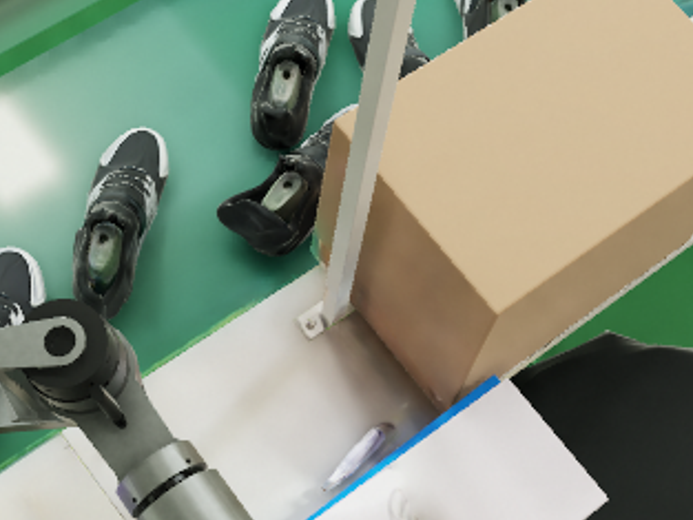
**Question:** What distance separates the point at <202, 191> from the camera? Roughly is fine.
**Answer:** 1.6 metres

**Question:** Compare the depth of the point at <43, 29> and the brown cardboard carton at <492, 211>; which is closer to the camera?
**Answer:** the brown cardboard carton at <492, 211>

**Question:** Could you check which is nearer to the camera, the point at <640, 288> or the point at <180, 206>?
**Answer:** the point at <180, 206>

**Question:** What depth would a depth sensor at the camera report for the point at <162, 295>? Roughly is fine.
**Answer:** 1.5 metres

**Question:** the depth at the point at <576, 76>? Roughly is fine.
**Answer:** 1.3 metres

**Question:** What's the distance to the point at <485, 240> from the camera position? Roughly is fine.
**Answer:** 1.2 metres

